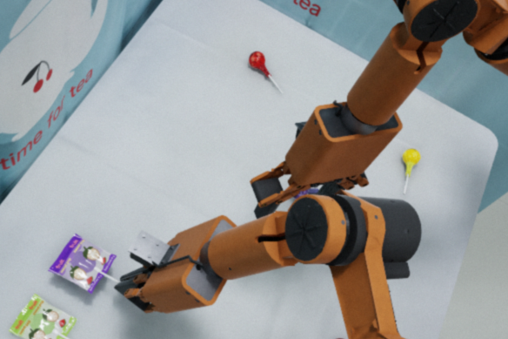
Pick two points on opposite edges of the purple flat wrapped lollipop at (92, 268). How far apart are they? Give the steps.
True span ≈ 7.9 cm
Endpoints: (61, 251), (118, 282)
Span in the image = √((118 − 61)² + (282 − 251)²) = 65 px
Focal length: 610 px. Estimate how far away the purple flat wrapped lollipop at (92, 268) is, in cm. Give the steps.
Distance from the camera = focal length × true span ÷ span in the image = 610 × 7.9 ÷ 65 = 74.1 cm
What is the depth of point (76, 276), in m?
0.714
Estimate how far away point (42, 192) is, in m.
0.794
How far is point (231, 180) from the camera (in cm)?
86.6
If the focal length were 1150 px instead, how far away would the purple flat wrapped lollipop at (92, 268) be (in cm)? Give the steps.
Distance from the camera = focal length × true span ÷ span in the image = 1150 × 7.9 ÷ 65 = 139.8 cm
